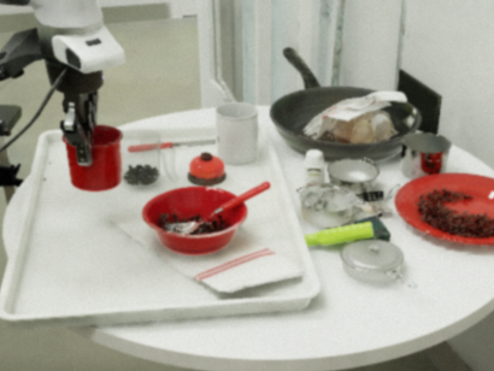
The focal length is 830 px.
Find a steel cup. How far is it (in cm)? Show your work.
Position in the image: (423, 159)
Edges: (401, 155), (447, 157)
Span in pixels = sqrt((447 - 401)**2 + (157 - 155)**2) = 46 px
Physical span ~ 8.7 cm
Distance from the camera = focal length * physical span / span in pixels = 830 * 8.7 / 46 = 157.0 cm
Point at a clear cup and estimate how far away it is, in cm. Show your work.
Position in the image: (146, 169)
Edges: (147, 128), (150, 186)
Span in pixels = sqrt((150 - 147)**2 + (186 - 128)**2) = 58 px
Physical span ~ 10.8 cm
Distance from the camera = focal length * physical span / span in pixels = 830 * 10.8 / 58 = 154.6 cm
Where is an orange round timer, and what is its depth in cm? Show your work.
Position in the image: (213, 171)
Edges: (189, 168), (225, 168)
Span in pixels = 225 - 189 = 36 px
Physical span ~ 6.5 cm
Distance from the camera = focal length * physical span / span in pixels = 830 * 6.5 / 36 = 149.9 cm
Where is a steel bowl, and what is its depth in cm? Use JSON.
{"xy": [364, 176], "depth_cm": 155.3}
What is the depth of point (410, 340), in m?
1.164
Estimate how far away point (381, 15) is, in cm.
215.7
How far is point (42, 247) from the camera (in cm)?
131.2
